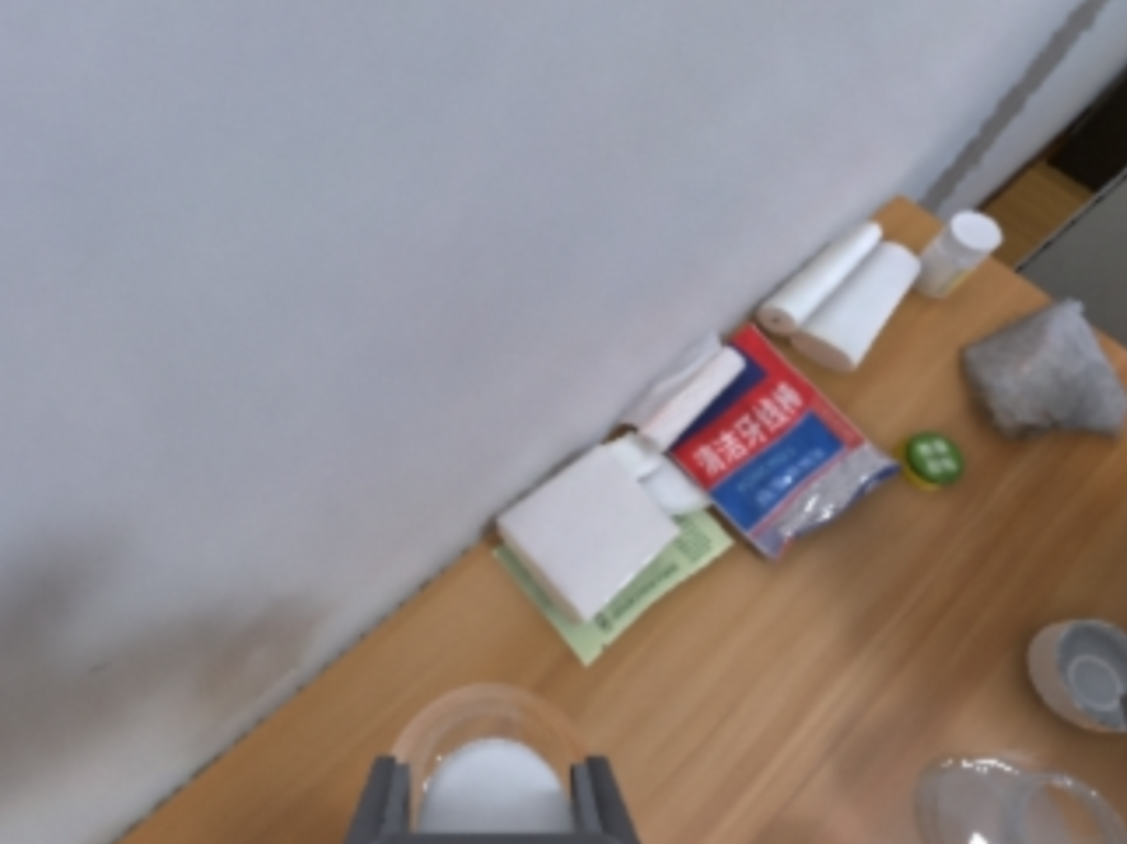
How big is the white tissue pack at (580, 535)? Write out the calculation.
True span ≈ 9.6 cm
Edge pixels: (532, 577), (639, 485)
Span in the image = √((639 − 532)² + (577 − 485)²) = 141 px
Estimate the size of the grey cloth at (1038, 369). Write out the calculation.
True span ≈ 9.2 cm
Edge pixels: (1015, 322), (1069, 430)
Span in the image = √((1069 − 1015)² + (430 − 322)²) = 121 px
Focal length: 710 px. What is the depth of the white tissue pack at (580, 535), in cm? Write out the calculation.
Distance = focal length × true span ÷ span in the image = 710 × 9.6 ÷ 141 = 48.3 cm
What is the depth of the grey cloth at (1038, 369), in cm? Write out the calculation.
Distance = focal length × true span ÷ span in the image = 710 × 9.2 ÷ 121 = 54.0 cm
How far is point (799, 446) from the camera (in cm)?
51.1
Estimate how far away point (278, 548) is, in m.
0.283
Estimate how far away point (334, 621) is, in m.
0.417
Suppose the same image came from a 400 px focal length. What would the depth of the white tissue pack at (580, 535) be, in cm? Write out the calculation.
Distance = focal length × true span ÷ span in the image = 400 × 9.6 ÷ 141 = 27.2 cm
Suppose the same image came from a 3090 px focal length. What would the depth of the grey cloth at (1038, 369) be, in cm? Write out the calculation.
Distance = focal length × true span ÷ span in the image = 3090 × 9.2 ÷ 121 = 234.9 cm
